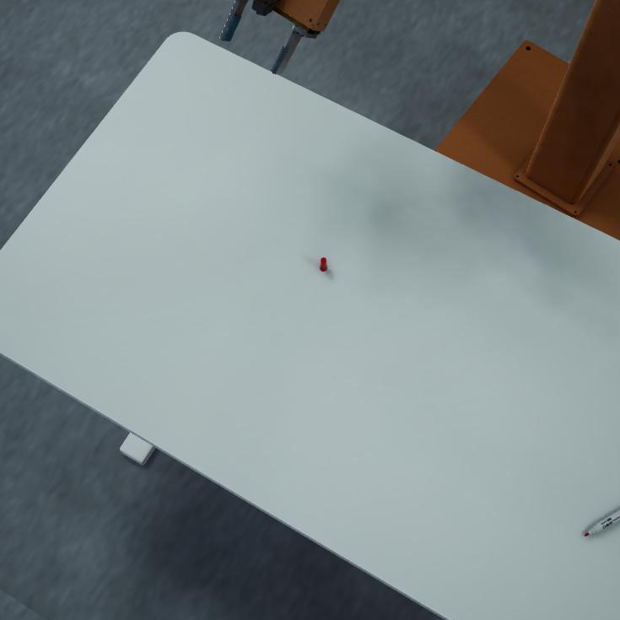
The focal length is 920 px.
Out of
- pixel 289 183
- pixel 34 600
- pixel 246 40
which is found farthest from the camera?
pixel 246 40

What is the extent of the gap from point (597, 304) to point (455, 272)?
0.240 metres

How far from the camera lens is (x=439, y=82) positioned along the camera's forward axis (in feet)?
8.554

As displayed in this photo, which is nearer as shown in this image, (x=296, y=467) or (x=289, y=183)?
(x=296, y=467)

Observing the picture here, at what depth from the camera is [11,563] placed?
212.1 cm

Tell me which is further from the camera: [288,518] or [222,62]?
[222,62]

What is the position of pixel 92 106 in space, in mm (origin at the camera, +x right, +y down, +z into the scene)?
(-614, -574, 2588)

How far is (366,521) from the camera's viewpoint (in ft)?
4.605

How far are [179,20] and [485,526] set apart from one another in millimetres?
1873

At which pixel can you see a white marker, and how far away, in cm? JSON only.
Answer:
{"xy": [614, 517], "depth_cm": 139.0}

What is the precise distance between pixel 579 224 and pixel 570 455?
0.410 metres

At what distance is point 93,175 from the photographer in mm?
1636

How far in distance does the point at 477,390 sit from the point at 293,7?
65.8cm

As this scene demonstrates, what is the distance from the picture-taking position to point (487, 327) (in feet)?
4.988

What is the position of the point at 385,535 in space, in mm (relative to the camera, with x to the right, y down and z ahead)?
(115, 343, 1396)

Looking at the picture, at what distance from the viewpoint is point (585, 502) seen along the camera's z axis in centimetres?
141.1

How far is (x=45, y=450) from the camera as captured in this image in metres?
2.219

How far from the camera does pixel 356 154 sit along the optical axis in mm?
1647
